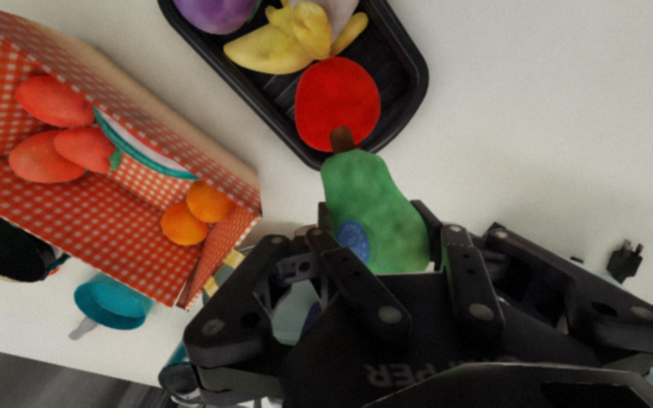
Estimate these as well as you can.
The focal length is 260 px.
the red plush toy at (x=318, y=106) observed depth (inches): 8.3
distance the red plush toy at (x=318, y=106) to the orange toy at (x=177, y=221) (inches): 8.9
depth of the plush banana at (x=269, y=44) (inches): 8.8
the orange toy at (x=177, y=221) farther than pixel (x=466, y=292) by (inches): 9.4
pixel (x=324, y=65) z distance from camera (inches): 8.4
